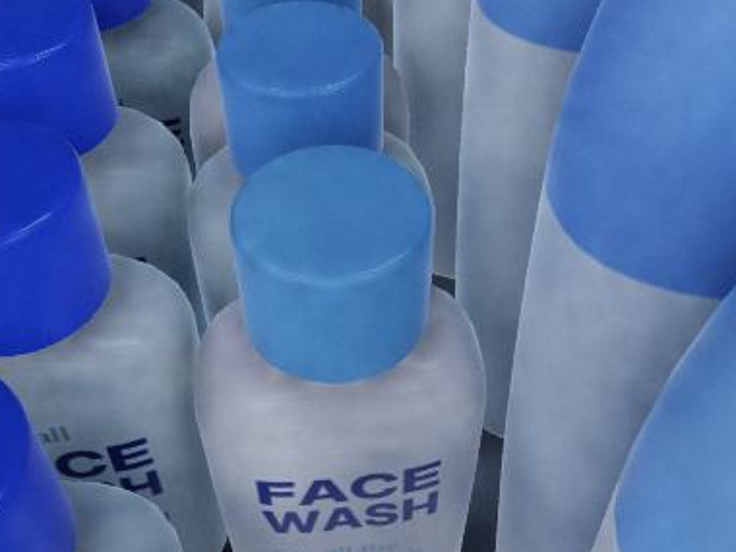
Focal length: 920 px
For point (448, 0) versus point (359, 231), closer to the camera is point (359, 231).
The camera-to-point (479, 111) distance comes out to one hundred forty-five millimetres.
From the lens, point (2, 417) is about ninety-five millimetres away.
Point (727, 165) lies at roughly eighty-six millimetres from the camera.
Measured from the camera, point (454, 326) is one hundred forty millimetres away.
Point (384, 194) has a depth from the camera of one hundred twenty millimetres.
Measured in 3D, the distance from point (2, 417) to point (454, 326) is sixty-eight millimetres.
